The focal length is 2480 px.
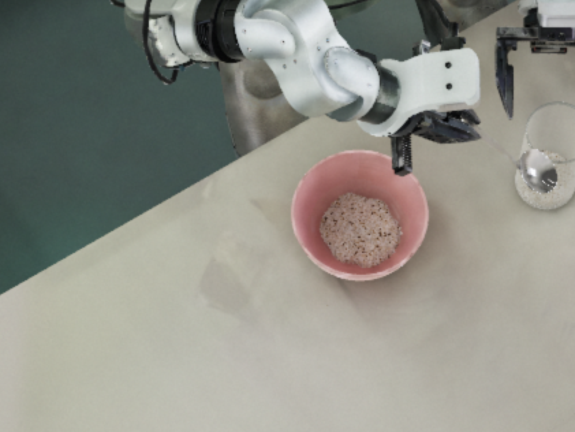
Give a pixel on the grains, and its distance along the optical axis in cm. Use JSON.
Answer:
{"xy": [350, 237], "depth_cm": 245.3}

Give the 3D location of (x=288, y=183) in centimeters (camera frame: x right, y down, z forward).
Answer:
(0.1, -3.2, 249.0)

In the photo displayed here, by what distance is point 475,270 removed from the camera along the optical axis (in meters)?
2.458

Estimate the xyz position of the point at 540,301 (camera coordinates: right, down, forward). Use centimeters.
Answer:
(24.9, 8.4, 244.6)

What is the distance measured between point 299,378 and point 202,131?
983 millimetres

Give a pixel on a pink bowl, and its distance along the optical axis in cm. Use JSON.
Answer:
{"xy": [403, 193], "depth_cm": 245.7}

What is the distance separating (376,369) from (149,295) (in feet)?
0.770

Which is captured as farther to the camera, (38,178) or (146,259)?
(38,178)

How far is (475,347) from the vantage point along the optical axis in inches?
95.59

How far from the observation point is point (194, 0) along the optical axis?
2099 millimetres

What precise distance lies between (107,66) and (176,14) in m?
1.293

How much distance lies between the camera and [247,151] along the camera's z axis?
2.703m

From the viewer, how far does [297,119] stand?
105.80 inches

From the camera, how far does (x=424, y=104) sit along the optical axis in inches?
81.91

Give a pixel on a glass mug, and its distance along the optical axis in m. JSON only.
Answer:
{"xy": [556, 123], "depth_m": 2.431}

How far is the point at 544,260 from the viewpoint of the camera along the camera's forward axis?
2462 millimetres

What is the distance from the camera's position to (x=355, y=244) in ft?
8.040

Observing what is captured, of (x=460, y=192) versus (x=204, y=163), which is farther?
(x=204, y=163)

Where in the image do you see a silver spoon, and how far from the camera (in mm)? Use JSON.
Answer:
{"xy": [544, 182], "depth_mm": 2301}

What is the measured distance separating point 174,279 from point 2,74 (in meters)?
1.002
